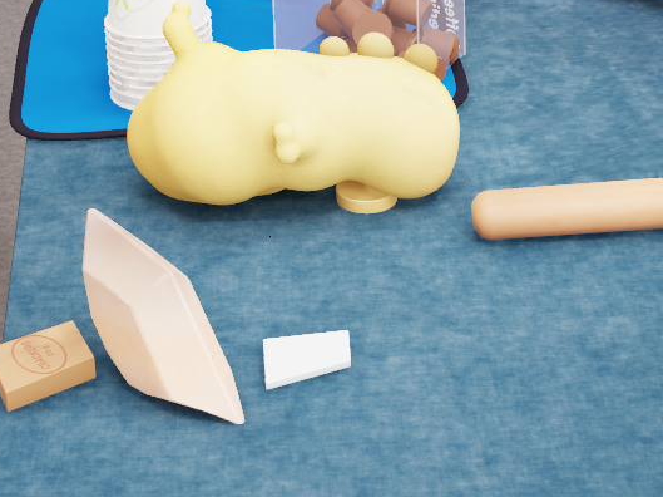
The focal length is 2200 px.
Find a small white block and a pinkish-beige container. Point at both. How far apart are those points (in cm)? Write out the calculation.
Small white block: at (285, 355), depth ≈ 122.2 cm
Pinkish-beige container: at (119, 285), depth ≈ 118.4 cm
Offset across the image ≈ 9.9 cm
Depth offset = 122.2 - 118.4 = 3.8 cm
Straight-line distance = sqrt(offset across the image^2 + depth offset^2) = sqrt(9.9^2 + 3.8^2) = 10.6 cm
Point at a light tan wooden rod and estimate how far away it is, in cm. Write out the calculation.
Location: (562, 201)
Edge pixels: (566, 184), (569, 234)
Apparent size = sqrt((569 - 566)^2 + (234 - 184)^2) = 50 px
Physical size ≈ 3.0 cm
Depth = focal length * physical size / apparent size = 2200 * 3.0 / 50 = 132.0 cm
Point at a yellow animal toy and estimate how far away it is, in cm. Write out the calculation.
Location: (307, 118)
Edge pixels: (145, 94), (458, 145)
Apparent size = sqrt((458 - 145)^2 + (145 - 94)^2) = 317 px
Physical size ≈ 19.7 cm
Depth = focal length * physical size / apparent size = 2200 * 19.7 / 317 = 136.7 cm
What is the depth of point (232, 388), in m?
1.184
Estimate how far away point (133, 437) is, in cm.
116.5
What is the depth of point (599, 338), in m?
1.233
